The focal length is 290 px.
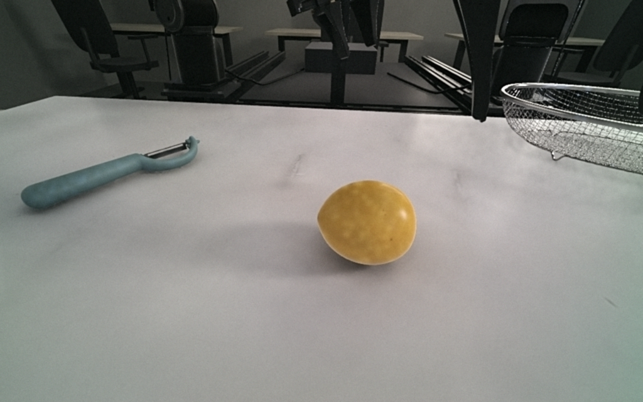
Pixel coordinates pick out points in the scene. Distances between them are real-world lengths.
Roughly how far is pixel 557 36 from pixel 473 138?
0.227 meters

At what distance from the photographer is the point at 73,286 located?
182mm

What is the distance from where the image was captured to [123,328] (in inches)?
6.27

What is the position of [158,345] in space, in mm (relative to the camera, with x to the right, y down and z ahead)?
(-86, 76, 152)

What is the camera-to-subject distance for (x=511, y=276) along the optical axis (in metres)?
0.198

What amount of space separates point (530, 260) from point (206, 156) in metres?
0.338

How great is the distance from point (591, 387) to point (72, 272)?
1.000ft

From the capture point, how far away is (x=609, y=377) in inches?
5.64

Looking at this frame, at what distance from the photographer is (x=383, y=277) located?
0.636 feet

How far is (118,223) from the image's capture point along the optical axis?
0.772 feet

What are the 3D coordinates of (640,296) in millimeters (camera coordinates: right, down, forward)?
(207, 62, 186)

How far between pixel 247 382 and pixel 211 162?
25.2cm

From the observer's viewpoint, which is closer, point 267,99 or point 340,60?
point 340,60

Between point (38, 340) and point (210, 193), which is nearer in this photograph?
point (38, 340)

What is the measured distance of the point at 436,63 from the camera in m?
1.013

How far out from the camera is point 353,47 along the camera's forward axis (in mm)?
967

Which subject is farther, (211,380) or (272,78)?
(272,78)

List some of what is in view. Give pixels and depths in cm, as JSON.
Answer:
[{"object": "silver wire mesh basket", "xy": [551, 111], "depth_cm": 31.1}, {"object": "yellow lemon", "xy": [377, 230], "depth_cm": 17.1}, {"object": "teal peeler", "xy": [34, 195], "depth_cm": 23.8}]
